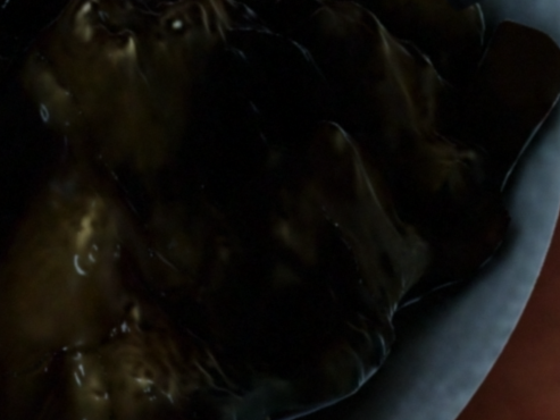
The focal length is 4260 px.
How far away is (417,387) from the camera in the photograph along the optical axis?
1.785ft

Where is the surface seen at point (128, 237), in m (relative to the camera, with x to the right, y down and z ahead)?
(-0.019, 0.003, 0.533)

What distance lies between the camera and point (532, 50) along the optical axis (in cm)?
56.0

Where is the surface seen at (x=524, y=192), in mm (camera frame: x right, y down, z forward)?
(32, -2, 557)

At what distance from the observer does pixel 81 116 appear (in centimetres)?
53.3

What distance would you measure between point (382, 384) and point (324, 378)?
0.019 metres

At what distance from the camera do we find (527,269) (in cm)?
55.0

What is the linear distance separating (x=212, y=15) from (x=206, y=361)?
0.146 ft

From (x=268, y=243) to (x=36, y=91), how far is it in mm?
35

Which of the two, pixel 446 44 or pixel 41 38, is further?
pixel 446 44

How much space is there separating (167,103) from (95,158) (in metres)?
0.012

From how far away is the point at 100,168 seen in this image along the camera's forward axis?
1.752 ft

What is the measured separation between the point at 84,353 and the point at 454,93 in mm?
70

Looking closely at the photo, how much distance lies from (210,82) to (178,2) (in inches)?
0.43

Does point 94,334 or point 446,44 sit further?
point 446,44

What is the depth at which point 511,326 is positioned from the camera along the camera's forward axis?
54.7 centimetres

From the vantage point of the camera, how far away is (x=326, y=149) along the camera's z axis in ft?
1.774

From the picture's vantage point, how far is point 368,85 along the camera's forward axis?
0.552 m

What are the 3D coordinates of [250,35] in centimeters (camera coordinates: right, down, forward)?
(-0.4, -2.2, 54.5)

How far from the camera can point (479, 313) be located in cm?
54.8
